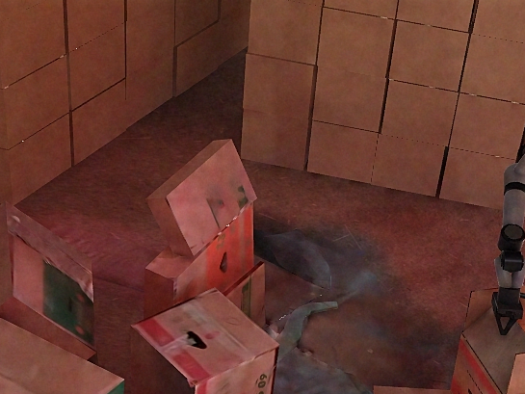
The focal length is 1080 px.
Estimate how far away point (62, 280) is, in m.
2.930
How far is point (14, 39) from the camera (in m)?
3.646
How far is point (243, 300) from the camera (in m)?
3.381
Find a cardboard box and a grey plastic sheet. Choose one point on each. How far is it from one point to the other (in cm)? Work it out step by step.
Cardboard box: at (187, 222), depth ~ 299.9 cm
Grey plastic sheet: at (313, 384), depth ~ 336.6 cm
Offset across the image ~ 60.1 cm
Depth offset = 336.6 - 299.9 = 36.7 cm
Straight-line distance = sqrt(offset across the image**2 + depth offset**2) = sqrt(60.1**2 + 36.7**2) = 70.4 cm
